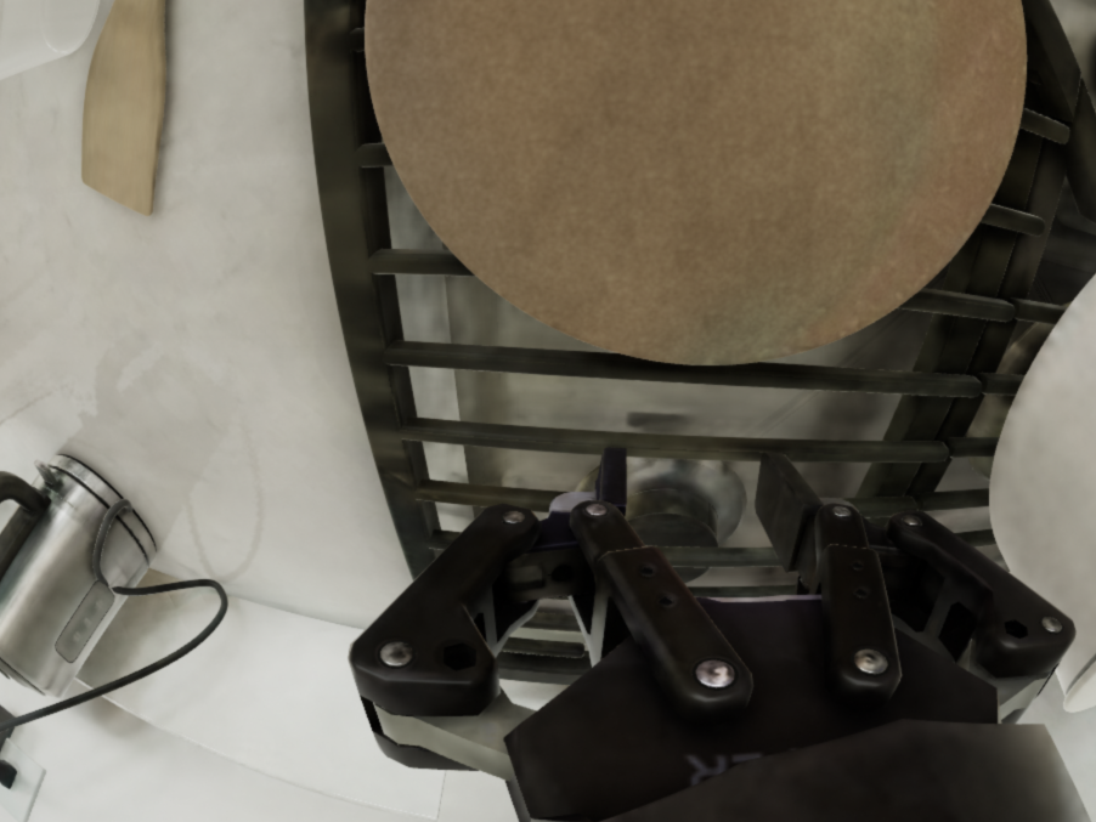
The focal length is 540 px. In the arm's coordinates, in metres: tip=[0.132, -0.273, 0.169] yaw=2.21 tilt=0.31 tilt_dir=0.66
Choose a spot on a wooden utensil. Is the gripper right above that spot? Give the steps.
Wooden utensil: at (112, 163)
Where the gripper would land: (671, 339)
Offset right in the picture ~ -0.273 m
Offset up in the picture ~ 0.096 m
Picture right, in the arm's axes = (cos(yaw), sin(yaw)) = (cos(2.21), sin(2.21)) = (-0.597, 0.803)
Picture up, in the arm's axes = (-sin(yaw), cos(yaw)) = (-0.803, -0.597)
Move = offset right * picture right + offset up * picture up = -0.273 * (-0.597, 0.803) + 0.096 * (-0.803, -0.597) = (0.086, -0.277) m
New position = tip + move = (0.132, -0.273) + (0.086, -0.277) = (0.218, -0.550) m
Length of the move = sqrt(0.086**2 + (-0.277)**2) = 0.290 m
Lined up (within 0.02 m)? 0.290 >= 0.02, so no
